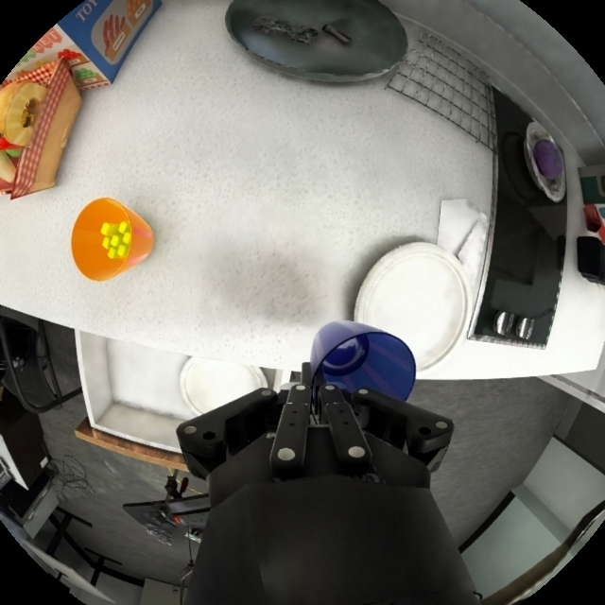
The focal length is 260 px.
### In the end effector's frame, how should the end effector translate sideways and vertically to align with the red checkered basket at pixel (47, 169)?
left 347 mm, up 227 mm

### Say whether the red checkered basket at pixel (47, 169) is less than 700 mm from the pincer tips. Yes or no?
yes

